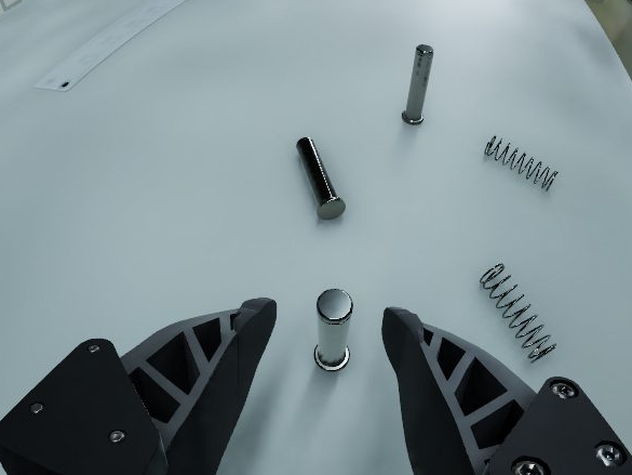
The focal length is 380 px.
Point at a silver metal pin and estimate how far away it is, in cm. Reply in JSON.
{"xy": [335, 354], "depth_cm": 14.6}
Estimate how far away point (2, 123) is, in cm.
28.6
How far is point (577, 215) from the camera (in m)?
0.214
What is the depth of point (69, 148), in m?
0.255
